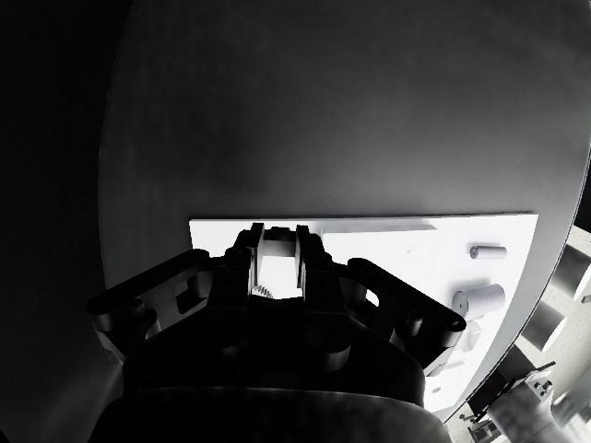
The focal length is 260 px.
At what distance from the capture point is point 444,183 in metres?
0.21

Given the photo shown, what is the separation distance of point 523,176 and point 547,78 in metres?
0.13

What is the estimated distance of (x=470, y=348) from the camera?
0.858 ft

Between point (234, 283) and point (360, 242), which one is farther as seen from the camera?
point (360, 242)

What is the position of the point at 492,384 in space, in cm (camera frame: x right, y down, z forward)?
(45.3, 39.3, 40.1)

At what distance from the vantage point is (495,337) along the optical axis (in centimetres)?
29.2

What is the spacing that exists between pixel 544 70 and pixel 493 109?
117mm

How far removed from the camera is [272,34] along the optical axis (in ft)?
0.55

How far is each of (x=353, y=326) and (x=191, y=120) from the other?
0.19m

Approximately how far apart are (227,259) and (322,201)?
0.12 m

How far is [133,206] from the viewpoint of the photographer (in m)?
0.21

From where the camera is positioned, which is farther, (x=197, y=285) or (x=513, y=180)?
(x=513, y=180)

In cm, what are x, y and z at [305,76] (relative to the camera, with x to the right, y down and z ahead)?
(0.7, -11.3, 18.1)

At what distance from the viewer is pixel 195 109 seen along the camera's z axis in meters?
0.19

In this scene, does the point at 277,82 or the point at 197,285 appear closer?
the point at 197,285

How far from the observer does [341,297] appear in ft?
0.26

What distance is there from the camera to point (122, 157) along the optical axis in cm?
19.9

